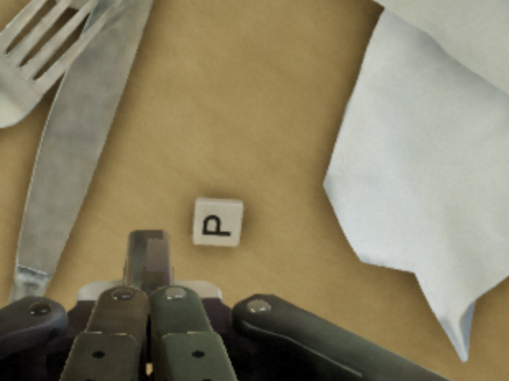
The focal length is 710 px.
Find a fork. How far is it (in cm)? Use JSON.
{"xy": [7, 96], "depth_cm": 26.0}
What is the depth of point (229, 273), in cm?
29.2
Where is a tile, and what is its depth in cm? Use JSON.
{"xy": [224, 217], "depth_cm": 27.7}
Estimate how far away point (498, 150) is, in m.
0.263
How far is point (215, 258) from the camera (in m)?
0.290
